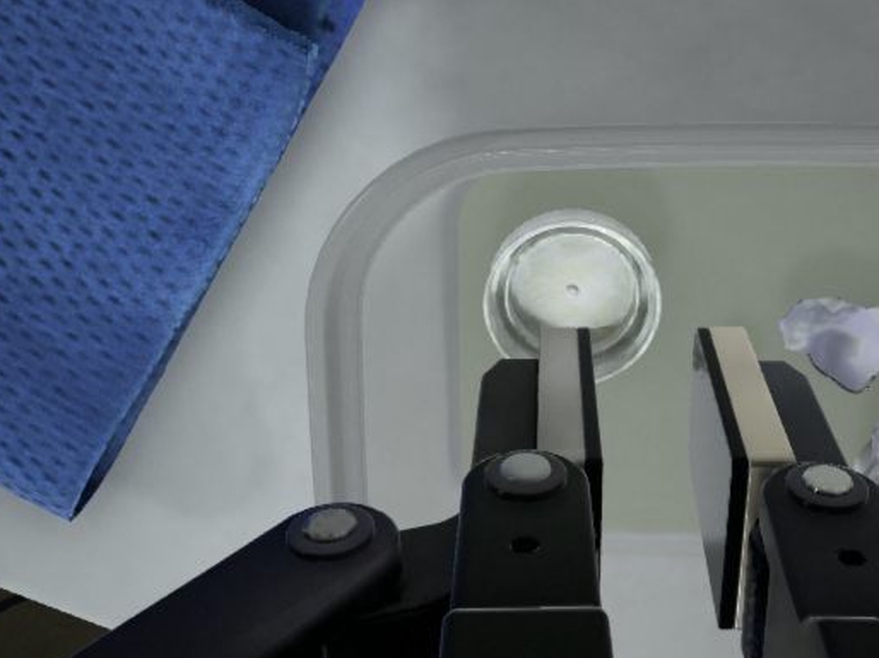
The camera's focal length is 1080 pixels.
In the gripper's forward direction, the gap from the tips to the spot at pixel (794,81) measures 0.059 metres.
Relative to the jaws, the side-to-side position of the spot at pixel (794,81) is 0.031 metres to the right.
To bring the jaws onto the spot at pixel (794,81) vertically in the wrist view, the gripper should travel 0.030 metres up.
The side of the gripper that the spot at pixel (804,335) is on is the right.
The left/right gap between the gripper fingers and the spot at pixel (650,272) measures 0.006 metres to the right.
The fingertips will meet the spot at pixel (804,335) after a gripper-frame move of 0.035 metres to the right, 0.016 metres down and 0.052 metres forward.
